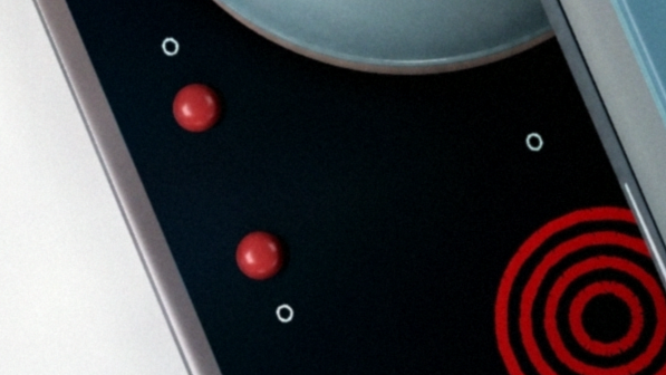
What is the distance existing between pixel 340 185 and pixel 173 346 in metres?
0.052

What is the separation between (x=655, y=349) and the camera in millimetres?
840

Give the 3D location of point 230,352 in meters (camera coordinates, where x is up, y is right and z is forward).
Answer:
(-0.037, -0.023, 0.843)

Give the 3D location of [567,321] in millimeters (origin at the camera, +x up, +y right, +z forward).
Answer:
(-30, 52, 842)

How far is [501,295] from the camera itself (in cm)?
84.3

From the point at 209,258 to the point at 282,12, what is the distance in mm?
64

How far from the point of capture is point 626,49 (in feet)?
1.854

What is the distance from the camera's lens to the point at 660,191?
0.570 metres

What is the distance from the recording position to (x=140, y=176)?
84.8 cm

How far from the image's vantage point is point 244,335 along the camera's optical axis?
33.20 inches

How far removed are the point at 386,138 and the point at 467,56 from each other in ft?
0.102

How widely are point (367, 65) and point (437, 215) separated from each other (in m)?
0.039

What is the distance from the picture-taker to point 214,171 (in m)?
0.847

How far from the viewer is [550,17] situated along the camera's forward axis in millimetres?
602

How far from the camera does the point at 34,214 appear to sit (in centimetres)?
85.1

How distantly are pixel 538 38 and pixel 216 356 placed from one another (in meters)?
0.101

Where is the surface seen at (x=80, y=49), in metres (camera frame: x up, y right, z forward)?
(0.031, -0.057, 0.851)
